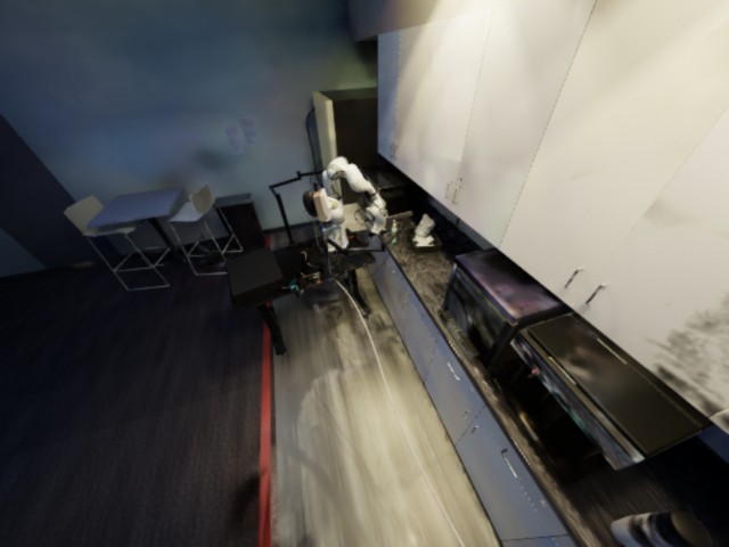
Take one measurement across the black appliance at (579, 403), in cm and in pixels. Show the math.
True span ≈ 49.4 cm
Edges: (532, 437), (638, 362)
Span in the image = √((638 - 532)² + (437 - 362)²) = 130 px
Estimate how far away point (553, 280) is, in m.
1.021
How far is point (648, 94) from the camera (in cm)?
64.5
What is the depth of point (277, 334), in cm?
233.4
